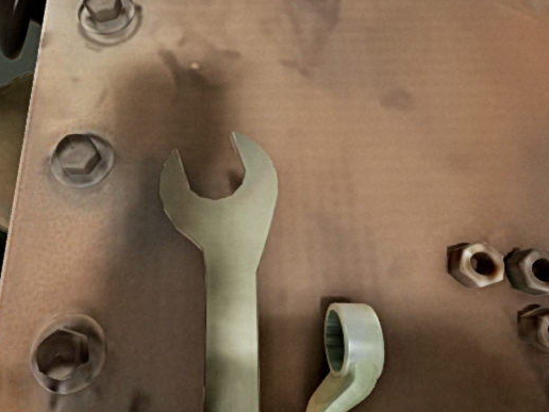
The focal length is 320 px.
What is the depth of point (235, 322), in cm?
7.1
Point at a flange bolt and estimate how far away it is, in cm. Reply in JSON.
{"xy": [83, 149], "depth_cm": 12.1}
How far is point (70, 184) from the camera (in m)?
0.124
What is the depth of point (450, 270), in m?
0.114
